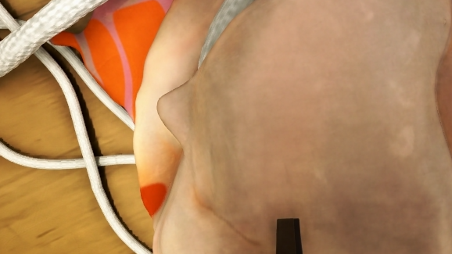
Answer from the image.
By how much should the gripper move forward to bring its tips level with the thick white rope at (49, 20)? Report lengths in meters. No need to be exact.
0.09 meters
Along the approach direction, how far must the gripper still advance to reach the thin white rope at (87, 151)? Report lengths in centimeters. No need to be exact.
12 centimeters
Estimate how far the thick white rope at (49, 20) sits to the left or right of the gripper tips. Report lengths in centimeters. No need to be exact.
left by 14 centimeters
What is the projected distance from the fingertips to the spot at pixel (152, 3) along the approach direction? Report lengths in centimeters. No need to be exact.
11 centimeters
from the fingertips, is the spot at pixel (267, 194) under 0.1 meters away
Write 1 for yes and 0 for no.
1
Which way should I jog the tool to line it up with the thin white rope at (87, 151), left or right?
left
